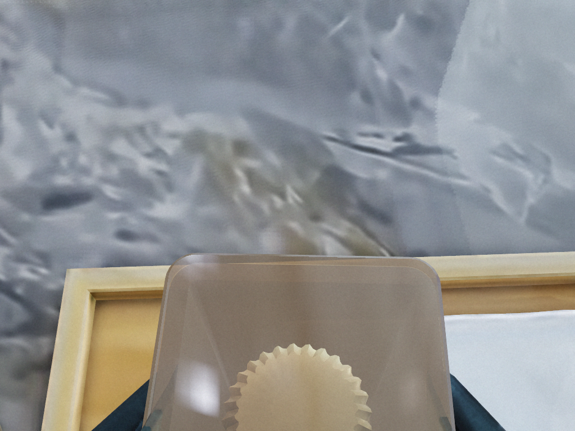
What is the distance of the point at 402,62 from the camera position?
295 millimetres

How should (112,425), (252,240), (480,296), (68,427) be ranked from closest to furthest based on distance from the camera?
1. (112,425)
2. (68,427)
3. (480,296)
4. (252,240)

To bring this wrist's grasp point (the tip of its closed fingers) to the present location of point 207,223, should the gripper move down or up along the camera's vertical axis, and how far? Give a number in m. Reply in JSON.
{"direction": "up", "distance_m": 0.027}

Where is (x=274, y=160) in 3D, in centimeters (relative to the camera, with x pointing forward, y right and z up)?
(26.7, -0.6, 2.5)

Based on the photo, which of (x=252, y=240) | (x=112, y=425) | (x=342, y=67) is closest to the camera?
(x=112, y=425)

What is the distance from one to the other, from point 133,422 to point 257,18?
0.267 meters

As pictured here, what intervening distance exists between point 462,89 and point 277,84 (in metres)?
0.089

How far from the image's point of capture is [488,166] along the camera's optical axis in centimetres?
26.5

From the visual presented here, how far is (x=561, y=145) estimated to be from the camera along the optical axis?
0.271 m

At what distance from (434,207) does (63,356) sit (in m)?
0.158

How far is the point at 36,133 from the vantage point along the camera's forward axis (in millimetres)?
275

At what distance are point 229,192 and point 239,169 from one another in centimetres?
1.3

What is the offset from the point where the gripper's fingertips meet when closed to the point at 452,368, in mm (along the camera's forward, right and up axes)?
(97, 52, -20)

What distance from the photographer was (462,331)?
0.201 meters

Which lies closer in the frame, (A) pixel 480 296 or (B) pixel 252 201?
(A) pixel 480 296

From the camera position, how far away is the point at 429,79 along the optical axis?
290mm

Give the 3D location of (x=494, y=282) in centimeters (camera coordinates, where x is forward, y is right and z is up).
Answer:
(22.3, 7.7, -2.5)

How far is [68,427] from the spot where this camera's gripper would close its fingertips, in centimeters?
12.8

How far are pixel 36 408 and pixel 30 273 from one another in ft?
0.179

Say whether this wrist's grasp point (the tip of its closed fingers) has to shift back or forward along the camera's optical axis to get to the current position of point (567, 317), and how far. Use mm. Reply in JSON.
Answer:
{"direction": "forward", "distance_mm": 107}

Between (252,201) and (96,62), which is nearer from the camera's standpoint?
(252,201)

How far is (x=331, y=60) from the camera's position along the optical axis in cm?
29.6

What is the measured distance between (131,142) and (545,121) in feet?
0.629

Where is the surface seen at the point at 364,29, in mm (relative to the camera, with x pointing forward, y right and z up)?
(306, 40, 95)

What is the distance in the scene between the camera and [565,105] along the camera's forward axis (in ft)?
0.924

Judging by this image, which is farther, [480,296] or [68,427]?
[480,296]

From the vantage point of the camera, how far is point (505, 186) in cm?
26.0
